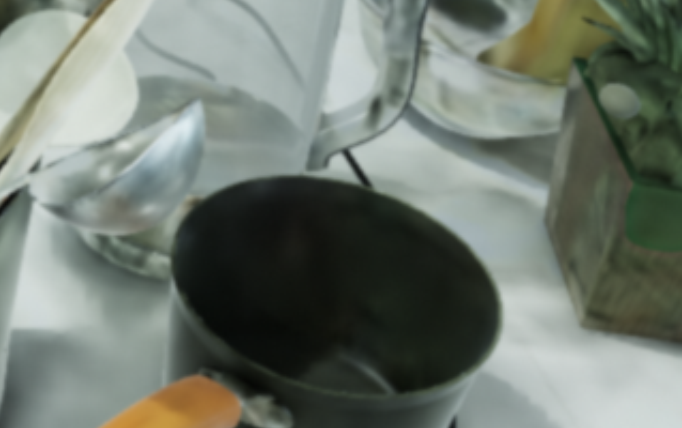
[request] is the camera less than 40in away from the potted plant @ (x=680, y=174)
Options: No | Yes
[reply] Yes
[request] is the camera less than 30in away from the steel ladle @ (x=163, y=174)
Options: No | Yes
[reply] Yes
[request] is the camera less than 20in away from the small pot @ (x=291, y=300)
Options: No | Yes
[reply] No
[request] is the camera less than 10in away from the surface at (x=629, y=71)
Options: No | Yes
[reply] No
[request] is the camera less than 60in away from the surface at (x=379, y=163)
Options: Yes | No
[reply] Yes
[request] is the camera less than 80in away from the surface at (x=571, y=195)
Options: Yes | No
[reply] Yes
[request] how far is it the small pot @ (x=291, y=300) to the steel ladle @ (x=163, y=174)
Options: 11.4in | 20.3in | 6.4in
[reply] 11.4in
